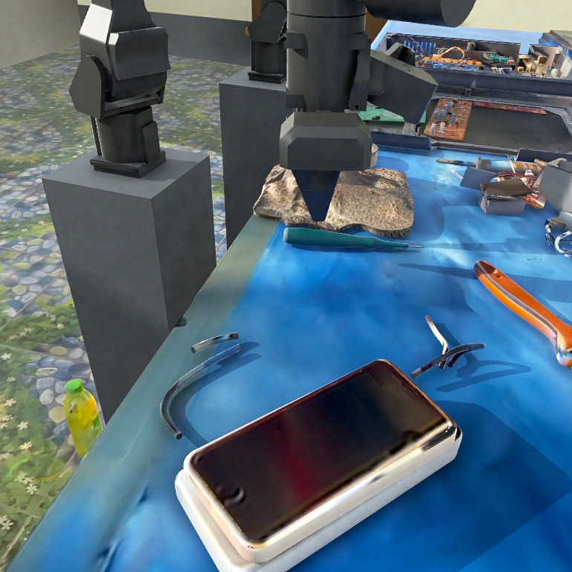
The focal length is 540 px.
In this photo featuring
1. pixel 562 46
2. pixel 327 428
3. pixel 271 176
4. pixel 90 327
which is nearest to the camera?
pixel 327 428

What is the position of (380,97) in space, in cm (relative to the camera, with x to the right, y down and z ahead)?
(7.1, -13.9, 41.0)

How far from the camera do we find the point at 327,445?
0.899 ft

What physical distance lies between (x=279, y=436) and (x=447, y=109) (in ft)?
2.365

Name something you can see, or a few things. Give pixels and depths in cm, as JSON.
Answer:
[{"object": "small heat sink", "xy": [490, 201], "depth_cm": 56.3}, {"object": "phone", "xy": [267, 502], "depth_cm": 24.6}]

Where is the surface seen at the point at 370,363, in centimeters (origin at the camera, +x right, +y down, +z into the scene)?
(5.2, 4.8, 32.9)

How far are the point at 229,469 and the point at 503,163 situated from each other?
0.533 m

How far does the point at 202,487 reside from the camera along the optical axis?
0.255 meters

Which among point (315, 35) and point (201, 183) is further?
point (201, 183)

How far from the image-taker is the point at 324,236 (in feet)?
1.623

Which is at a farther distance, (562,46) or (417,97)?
(562,46)

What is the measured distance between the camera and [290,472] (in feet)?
0.854

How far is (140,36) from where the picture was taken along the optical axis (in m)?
0.546

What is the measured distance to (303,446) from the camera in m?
0.274

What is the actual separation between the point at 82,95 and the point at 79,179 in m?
0.090

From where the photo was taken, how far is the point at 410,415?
291mm

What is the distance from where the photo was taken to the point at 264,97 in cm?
97.0

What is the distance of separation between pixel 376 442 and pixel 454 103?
74.3cm
